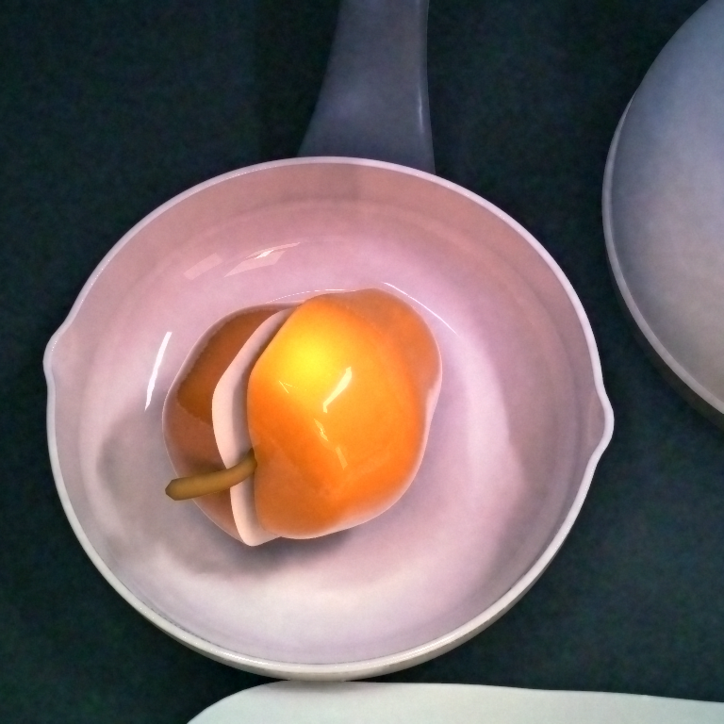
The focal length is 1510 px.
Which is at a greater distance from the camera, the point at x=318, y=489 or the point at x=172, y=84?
point at x=172, y=84
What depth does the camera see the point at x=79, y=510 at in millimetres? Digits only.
316
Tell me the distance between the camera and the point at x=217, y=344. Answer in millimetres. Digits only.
304
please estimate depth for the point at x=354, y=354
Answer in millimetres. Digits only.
298
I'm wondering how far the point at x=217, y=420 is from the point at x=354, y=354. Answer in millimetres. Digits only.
30
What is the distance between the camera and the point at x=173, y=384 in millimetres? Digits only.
308
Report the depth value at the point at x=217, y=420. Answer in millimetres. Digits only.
300
